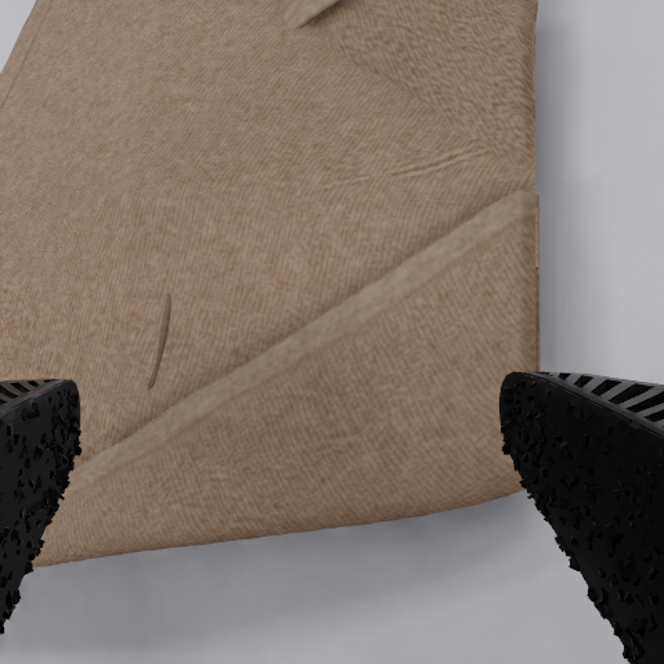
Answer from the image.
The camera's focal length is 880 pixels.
Weighing pixel (53, 660) against pixel (234, 334), the one closer to the hand is pixel (234, 334).
The lateral move that lines the hand up with pixel (639, 54) is 134 millimeters to the right.
To aim directly at pixel (639, 54), the end effector must shift, in its own camera frame, up.
Only counting the approach direction, pixel (639, 54) is forward of the fingertip plane by 203 millimeters.
